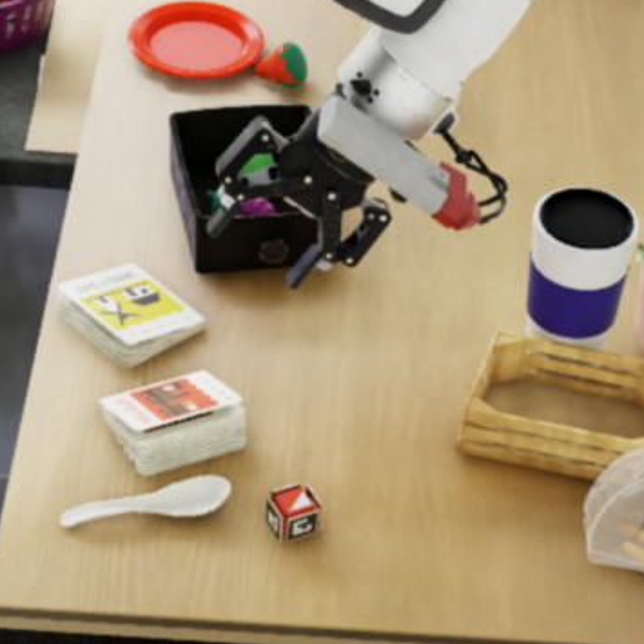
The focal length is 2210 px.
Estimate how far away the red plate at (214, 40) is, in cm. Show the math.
True size ≈ 14.0 cm
Opposite edges: (126, 40), (264, 40)
Size in pixels = 264 - 126 = 138 px
Distance from the camera = focal length × true size / size in pixels = 2210 × 14.0 / 138 = 224.2 cm
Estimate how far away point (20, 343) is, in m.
2.652
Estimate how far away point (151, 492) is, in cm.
182.9
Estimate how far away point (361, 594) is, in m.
1.776
